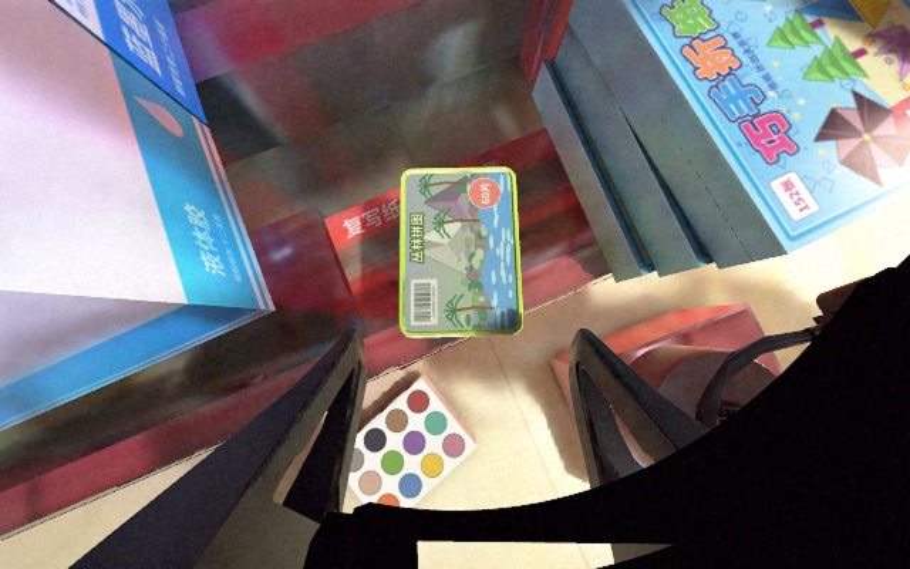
fingertip-to-blue white box located at (137, 24) lateral offset ... 18.1 cm to the left
the blue white box located at (137, 24) forward offset from the jaw tips along the approach axis ... 14.8 cm
fingertips to the blue box located at (617, 169) ... 11.7 cm
closest to end effector among pixel (845, 169) and pixel (494, 229) ... Pixel (494, 229)
the green puzzle box located at (458, 214) axial distance ahead of gripper ... 7.4 cm
pixel (93, 238) side relative to gripper (left/right) ... Left
